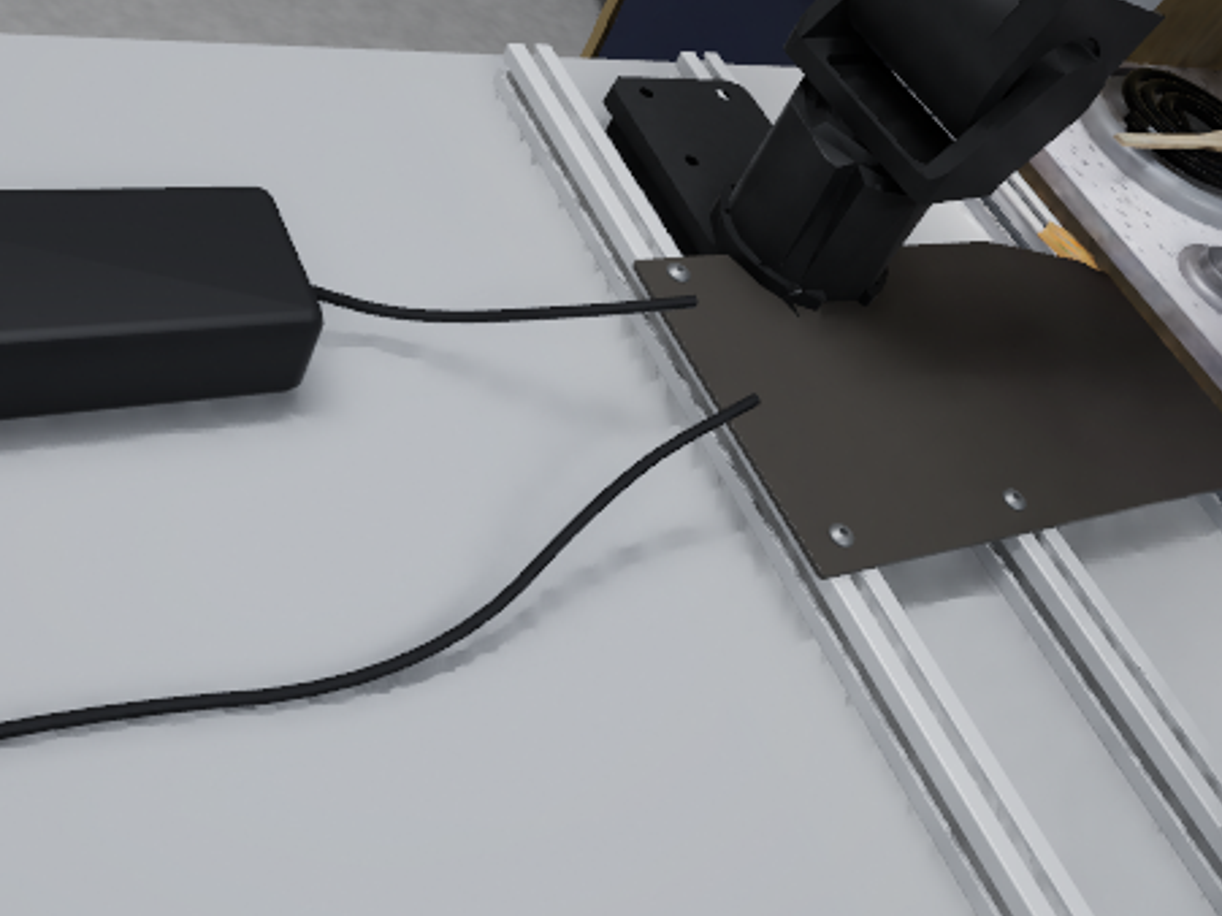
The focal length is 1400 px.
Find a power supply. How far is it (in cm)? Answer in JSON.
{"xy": [33, 261], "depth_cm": 36.7}
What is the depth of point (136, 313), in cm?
36.9
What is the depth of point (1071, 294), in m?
0.578
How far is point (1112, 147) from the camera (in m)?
0.746
